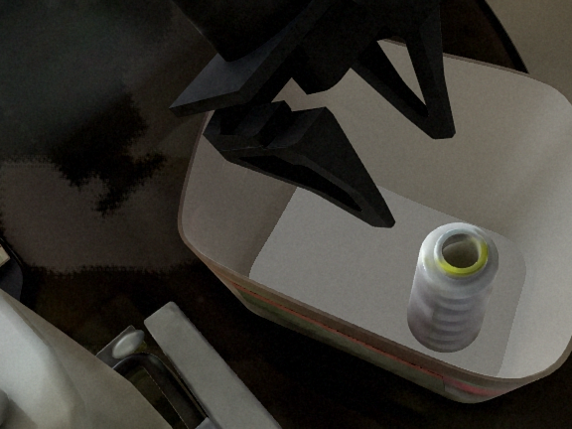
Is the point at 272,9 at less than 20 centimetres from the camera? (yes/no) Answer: No
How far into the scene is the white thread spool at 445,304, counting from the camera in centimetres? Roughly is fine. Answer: Around 36 centimetres
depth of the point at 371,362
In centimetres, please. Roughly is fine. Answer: Around 44 centimetres
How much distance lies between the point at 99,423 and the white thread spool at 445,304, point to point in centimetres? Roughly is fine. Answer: Around 22 centimetres
